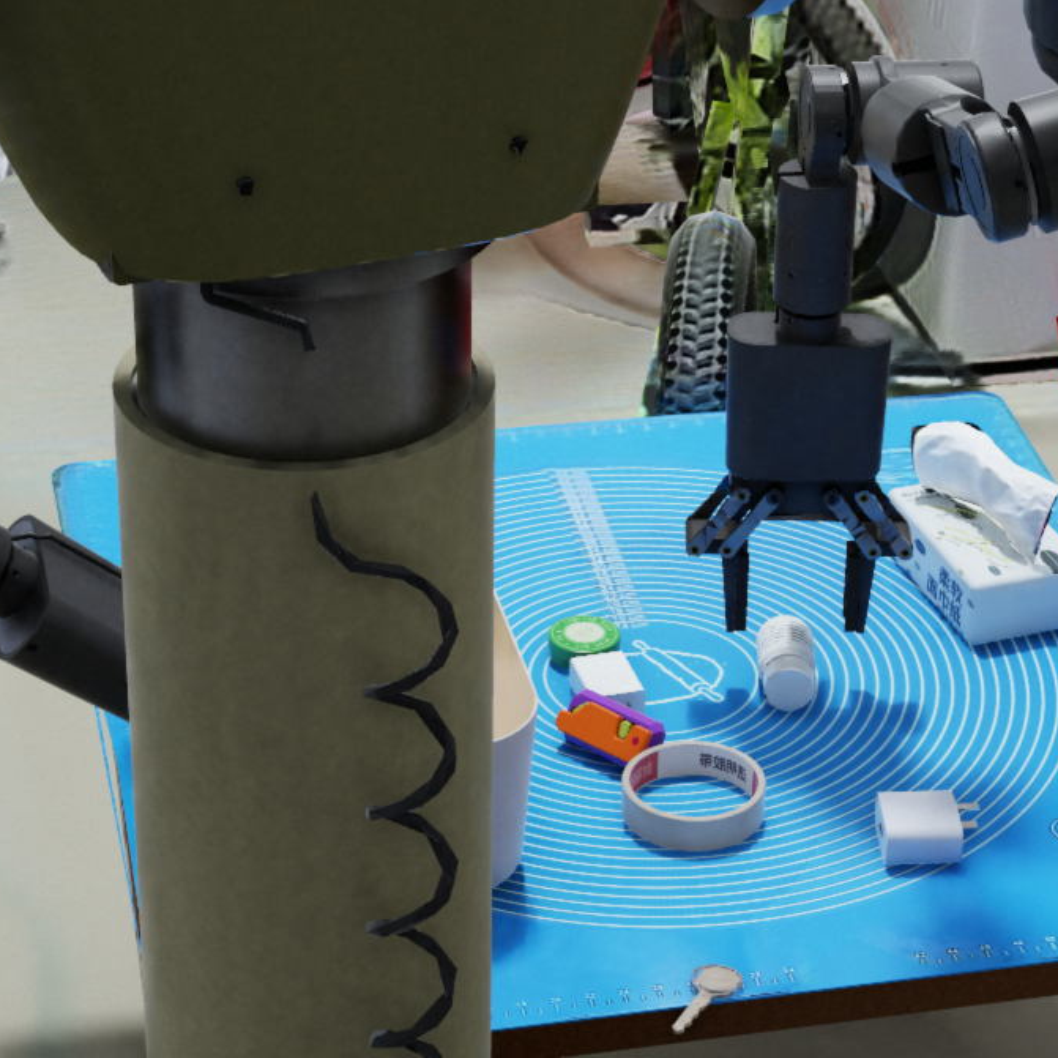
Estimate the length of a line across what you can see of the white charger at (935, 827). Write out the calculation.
Actual size ≈ 6.2 cm
Edges: (875, 827), (977, 827)
Apparent size = 977 − 875 = 102 px
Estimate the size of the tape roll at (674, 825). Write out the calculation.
Actual size ≈ 8.4 cm
Edges: (621, 796), (764, 796)
Apparent size = 764 − 621 = 143 px
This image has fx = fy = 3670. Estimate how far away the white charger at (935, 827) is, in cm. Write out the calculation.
Depth = focal length × actual size ÷ apparent size = 3670 × 6.2 ÷ 102 = 223.1 cm
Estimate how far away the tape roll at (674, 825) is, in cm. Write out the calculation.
Depth = focal length × actual size ÷ apparent size = 3670 × 8.4 ÷ 143 = 215.6 cm
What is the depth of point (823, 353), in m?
2.174
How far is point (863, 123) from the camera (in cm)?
202.4
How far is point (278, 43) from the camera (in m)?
1.333
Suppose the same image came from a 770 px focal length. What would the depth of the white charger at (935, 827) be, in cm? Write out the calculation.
Depth = focal length × actual size ÷ apparent size = 770 × 6.2 ÷ 102 = 46.8 cm
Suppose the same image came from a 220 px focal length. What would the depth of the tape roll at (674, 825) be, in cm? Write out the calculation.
Depth = focal length × actual size ÷ apparent size = 220 × 8.4 ÷ 143 = 12.9 cm
